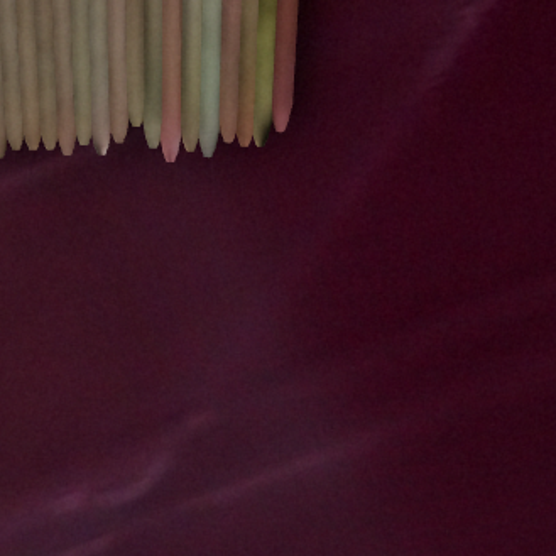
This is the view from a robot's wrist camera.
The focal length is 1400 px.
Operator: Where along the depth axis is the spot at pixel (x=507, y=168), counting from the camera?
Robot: Looks like 0.142m.
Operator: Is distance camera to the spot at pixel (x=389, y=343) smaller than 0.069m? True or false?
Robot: False.
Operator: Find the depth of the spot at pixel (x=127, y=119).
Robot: It's roughly 0.136m from the lens.
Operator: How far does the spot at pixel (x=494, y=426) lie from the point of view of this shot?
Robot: Maybe 0.151m.
